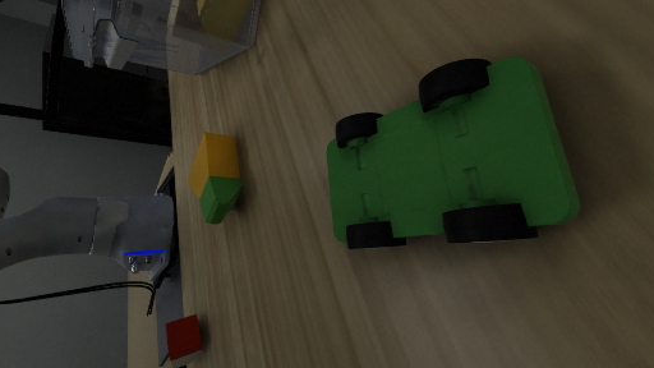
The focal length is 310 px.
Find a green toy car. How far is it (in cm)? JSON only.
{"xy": [507, 138], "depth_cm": 9.5}
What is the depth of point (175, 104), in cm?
56.9
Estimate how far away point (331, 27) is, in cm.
21.0
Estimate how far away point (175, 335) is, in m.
0.322
